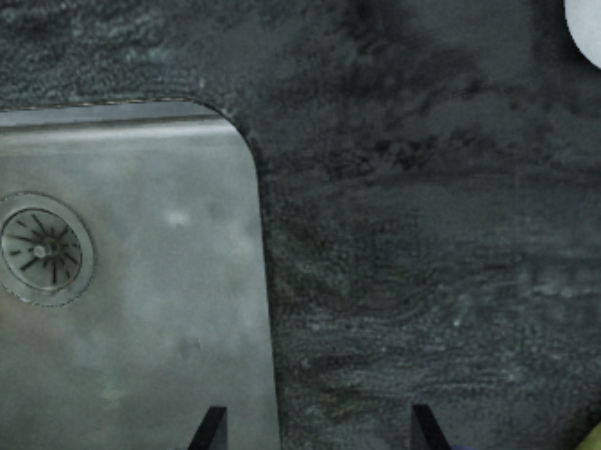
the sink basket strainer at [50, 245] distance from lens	17.7 in.
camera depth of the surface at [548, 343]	9.2 in.
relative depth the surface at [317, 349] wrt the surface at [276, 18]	1.5 in.
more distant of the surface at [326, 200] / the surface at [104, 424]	The surface at [104, 424].
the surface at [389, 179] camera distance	8.9 in.
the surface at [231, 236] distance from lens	15.7 in.
